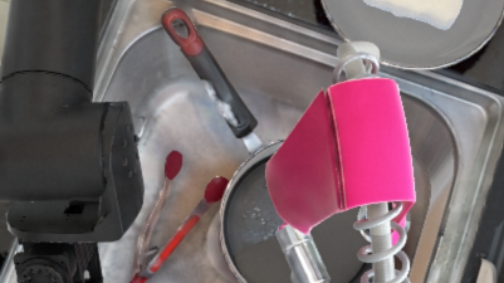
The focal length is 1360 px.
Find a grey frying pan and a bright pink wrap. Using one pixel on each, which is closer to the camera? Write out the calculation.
Grey frying pan: at (473, 29), depth: about 144.3 cm
Bright pink wrap: at (304, 180), depth: about 84.9 cm
Depths: 84.9 < 144.3
Closer to the camera: bright pink wrap
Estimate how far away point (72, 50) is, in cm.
108.0
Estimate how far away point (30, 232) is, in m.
1.069
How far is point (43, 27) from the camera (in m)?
1.078
